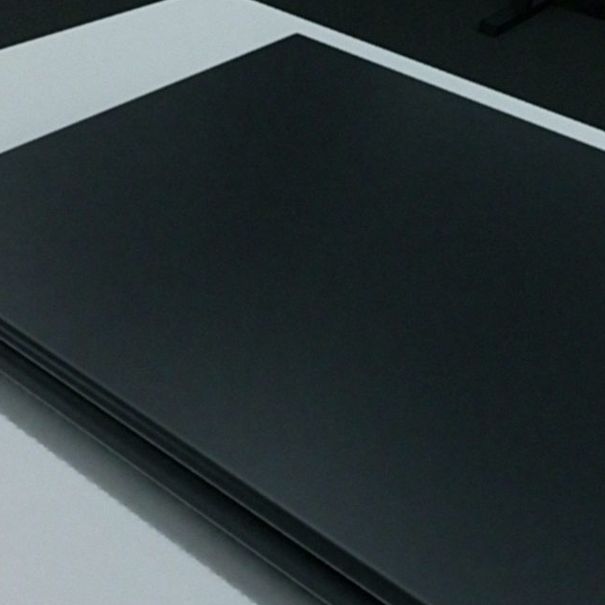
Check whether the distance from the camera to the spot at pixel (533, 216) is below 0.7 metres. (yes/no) yes
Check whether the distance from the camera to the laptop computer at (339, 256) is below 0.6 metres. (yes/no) yes
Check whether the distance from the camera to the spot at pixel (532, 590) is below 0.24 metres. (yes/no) yes
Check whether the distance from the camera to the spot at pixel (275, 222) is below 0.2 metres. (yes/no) no
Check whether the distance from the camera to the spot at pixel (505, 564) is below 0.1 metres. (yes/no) no
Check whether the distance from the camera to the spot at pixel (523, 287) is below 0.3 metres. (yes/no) yes
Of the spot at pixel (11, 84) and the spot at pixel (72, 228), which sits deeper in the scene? the spot at pixel (11, 84)
